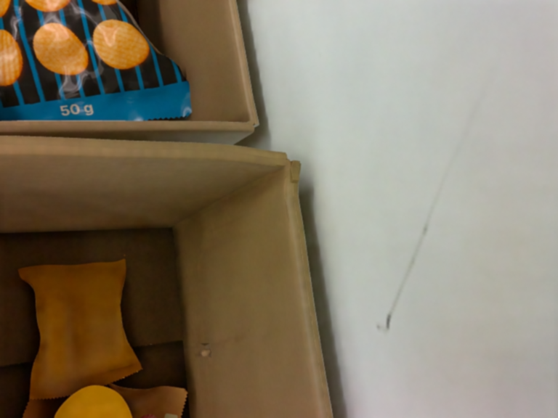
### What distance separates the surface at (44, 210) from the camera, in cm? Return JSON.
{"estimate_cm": 31.7}

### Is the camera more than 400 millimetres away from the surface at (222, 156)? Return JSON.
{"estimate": false}

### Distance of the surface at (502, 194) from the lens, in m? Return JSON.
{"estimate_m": 0.194}

